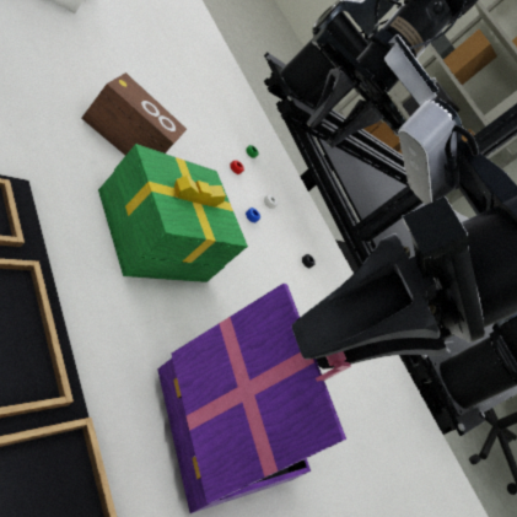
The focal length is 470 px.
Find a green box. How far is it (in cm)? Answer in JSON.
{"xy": [114, 208], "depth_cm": 39.5}
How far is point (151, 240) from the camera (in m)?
0.361
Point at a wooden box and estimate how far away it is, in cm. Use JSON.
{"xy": [143, 125], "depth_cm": 44.7}
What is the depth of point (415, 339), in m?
0.270
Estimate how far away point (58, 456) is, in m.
0.267
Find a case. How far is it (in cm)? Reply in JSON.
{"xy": [230, 434], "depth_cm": 30.0}
